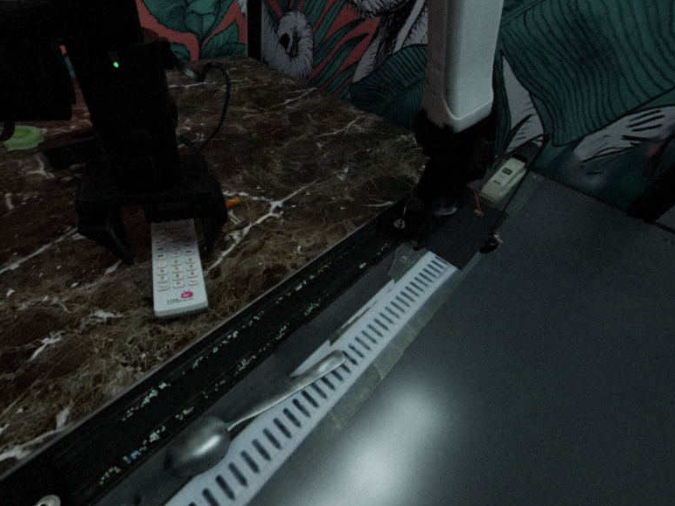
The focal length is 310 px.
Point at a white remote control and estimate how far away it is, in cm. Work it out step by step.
Location: (177, 292)
Edges: (153, 271), (201, 266)
Span in pixels = √((201 − 153)² + (271 − 266)²) = 48 px
Actual span ≈ 4.7 cm
Depth = focal length × actual span / span in pixels = 310 × 4.7 / 48 = 30.4 cm
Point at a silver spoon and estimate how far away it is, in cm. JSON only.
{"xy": [212, 438], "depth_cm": 22.8}
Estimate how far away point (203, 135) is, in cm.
56.2
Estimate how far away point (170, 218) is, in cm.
27.7
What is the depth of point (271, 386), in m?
0.270
